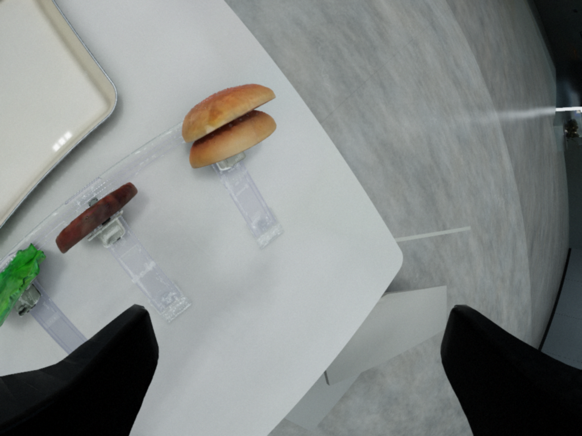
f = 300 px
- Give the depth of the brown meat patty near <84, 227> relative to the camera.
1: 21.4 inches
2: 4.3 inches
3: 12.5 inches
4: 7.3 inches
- 4
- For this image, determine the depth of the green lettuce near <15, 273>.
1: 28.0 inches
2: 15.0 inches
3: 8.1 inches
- 3
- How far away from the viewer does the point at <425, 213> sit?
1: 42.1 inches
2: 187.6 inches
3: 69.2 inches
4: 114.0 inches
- 3
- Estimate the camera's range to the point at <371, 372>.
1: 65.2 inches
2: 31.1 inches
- 1
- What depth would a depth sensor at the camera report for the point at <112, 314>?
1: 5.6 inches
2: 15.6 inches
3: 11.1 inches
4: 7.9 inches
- 3
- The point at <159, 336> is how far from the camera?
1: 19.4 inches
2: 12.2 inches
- 2
